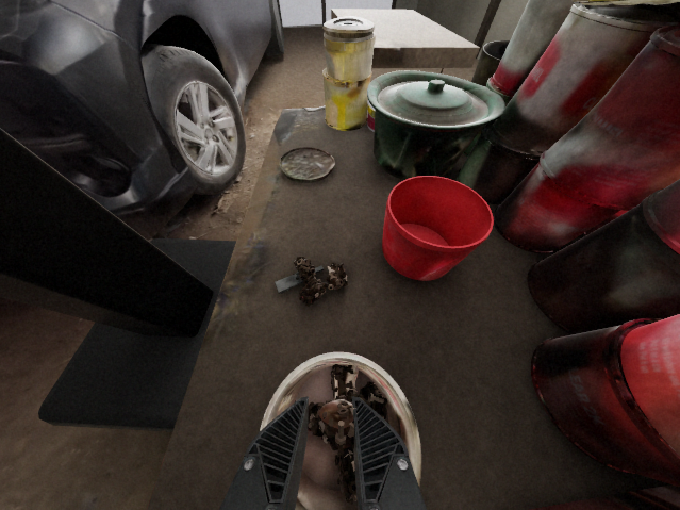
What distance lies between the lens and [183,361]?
0.574 m

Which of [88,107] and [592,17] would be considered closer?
[592,17]

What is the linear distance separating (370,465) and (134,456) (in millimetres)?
1033

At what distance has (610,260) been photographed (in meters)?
0.187

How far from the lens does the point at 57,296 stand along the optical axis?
0.330 meters

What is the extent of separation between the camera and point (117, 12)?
0.619 metres

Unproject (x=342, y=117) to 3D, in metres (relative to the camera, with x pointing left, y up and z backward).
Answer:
(-0.005, 0.307, -0.462)

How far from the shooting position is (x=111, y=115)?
24.56 inches

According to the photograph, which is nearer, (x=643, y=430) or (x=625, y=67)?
(x=643, y=430)

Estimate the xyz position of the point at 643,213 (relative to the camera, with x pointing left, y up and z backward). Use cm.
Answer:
(-24.4, 3.4, -16.8)

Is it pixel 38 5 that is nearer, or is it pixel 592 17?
pixel 592 17

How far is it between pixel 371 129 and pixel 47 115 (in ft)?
2.751

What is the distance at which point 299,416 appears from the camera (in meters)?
0.125

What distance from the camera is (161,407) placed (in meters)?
0.520

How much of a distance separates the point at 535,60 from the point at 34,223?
724mm

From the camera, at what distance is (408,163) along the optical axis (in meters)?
0.349

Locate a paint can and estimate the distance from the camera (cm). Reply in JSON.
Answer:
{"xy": [561, 378], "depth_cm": 18.5}

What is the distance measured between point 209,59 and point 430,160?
4.890ft
